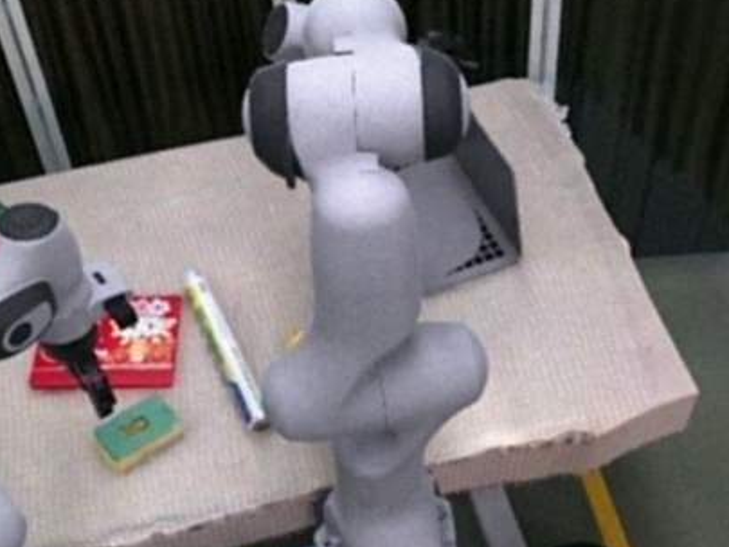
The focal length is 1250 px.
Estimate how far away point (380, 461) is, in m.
1.448
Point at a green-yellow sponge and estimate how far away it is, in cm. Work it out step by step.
Position in the image: (148, 439)
Edge pixels: (101, 453), (170, 412)
Apparent size = sqrt((170 - 101)^2 + (453 - 412)^2) = 80 px
True size: about 11.0 cm
Depth = focal length * true size / apparent size = 1250 * 11.0 / 80 = 171.9 cm
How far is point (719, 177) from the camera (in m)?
2.563
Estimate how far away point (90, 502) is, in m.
1.712
